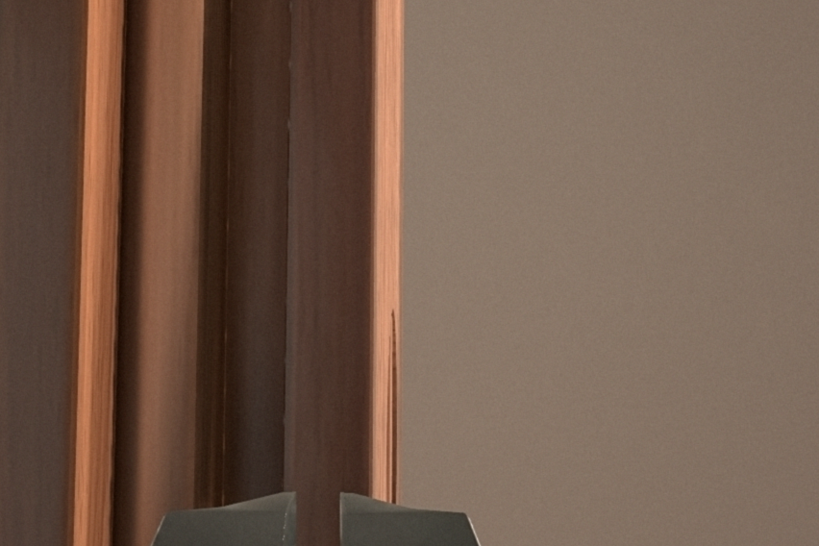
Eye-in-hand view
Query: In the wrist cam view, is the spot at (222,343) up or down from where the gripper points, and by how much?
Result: Should be 0.016 m up.
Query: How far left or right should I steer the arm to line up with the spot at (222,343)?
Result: Looks like 0.018 m left.
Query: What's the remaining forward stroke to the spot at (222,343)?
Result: Something like 0.063 m.
